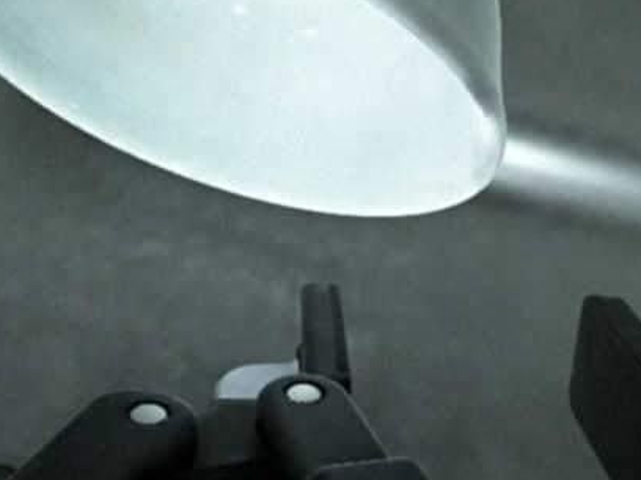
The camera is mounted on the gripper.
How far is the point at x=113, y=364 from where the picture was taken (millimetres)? 272 millimeters
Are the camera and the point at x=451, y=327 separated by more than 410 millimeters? no
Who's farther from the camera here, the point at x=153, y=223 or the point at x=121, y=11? the point at x=153, y=223
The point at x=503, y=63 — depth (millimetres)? 254 millimeters
